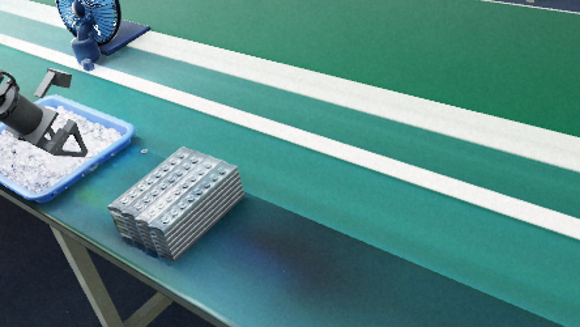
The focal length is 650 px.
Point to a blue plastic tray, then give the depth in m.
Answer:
[124,140], 1.320 m

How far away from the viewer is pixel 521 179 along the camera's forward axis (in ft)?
3.566

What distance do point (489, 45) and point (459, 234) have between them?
59.6 cm

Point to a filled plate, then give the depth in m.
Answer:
(204, 190), 1.078 m

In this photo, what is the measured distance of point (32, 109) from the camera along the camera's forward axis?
1.064 meters

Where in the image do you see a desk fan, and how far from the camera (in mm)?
(99,0), 1643 mm

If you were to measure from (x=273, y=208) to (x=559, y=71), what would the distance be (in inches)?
25.45

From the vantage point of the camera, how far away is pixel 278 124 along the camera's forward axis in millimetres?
1327

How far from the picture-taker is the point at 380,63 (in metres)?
1.462

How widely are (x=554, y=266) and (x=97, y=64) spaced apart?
1.225 m

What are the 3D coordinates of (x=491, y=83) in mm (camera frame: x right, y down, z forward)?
(400, -158, 1330)

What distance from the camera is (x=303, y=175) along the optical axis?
1184 millimetres

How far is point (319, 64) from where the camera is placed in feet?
4.926

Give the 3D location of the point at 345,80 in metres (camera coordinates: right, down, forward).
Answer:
(0.118, -0.177, 1.422)

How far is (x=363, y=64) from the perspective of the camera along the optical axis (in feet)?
4.820

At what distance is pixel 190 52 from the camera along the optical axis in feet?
5.416

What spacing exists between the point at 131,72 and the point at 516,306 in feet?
3.622

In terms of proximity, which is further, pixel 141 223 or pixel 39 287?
pixel 39 287

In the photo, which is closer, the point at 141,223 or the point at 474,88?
the point at 141,223

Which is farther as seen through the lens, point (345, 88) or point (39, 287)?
point (39, 287)
